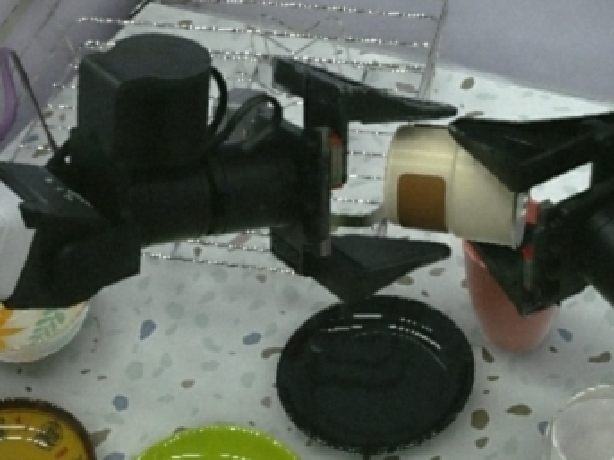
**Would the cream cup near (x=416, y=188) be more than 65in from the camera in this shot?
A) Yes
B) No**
B

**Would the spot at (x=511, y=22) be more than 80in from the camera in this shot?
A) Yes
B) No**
B

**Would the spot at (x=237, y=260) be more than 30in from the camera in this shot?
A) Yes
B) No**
A

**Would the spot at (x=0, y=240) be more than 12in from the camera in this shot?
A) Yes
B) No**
A

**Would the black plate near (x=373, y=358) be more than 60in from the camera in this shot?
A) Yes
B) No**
B

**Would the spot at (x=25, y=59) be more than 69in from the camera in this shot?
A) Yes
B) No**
B

